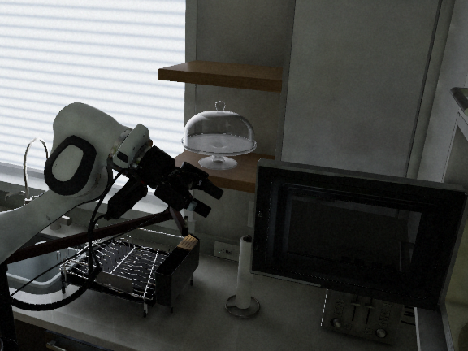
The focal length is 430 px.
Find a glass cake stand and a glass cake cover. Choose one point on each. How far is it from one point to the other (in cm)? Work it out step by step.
Glass cake stand: pixel (214, 162), depth ≈ 160.5 cm
Glass cake cover: pixel (226, 127), depth ≈ 148.0 cm
Gap in the image plane ≈ 12.3 cm
Depth gap = 160.5 - 148.0 = 12.5 cm
Straight-line distance = √(gap in the image plane² + depth gap²) = √(12.3² + 12.5²) = 17.5 cm
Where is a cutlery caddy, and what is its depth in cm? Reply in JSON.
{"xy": [186, 253], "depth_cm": 183.5}
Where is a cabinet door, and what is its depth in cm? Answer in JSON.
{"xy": [461, 57], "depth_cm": 86.8}
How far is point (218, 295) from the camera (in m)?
1.742
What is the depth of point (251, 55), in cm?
165.4
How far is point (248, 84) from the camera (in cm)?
135.8
